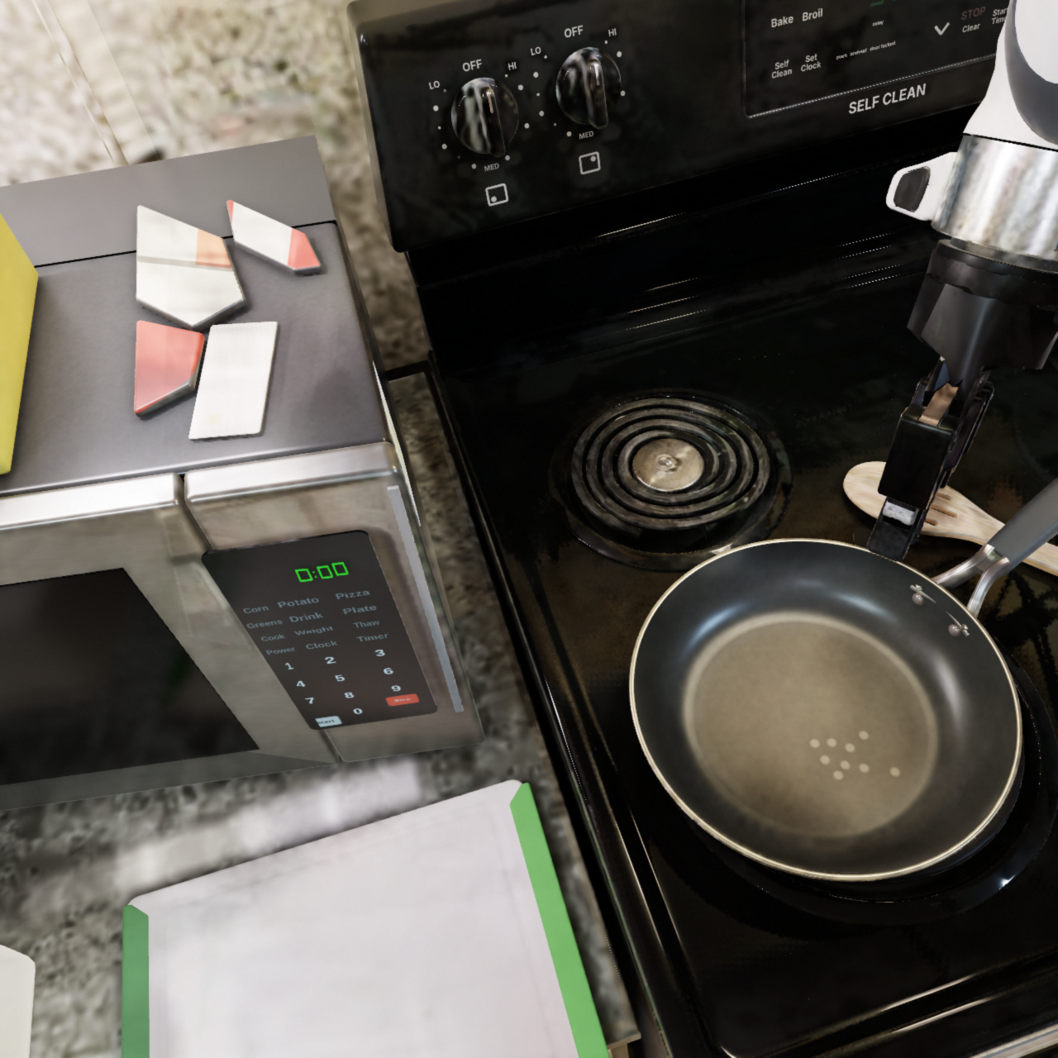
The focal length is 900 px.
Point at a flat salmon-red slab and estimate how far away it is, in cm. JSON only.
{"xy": [156, 388], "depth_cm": 45.1}
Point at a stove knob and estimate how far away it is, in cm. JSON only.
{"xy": [493, 124], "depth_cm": 58.6}
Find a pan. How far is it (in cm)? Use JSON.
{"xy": [841, 656], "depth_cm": 56.0}
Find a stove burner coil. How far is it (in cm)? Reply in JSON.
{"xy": [655, 464], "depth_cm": 68.2}
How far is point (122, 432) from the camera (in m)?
0.441
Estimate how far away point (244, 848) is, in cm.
60.0
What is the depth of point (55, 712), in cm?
52.8
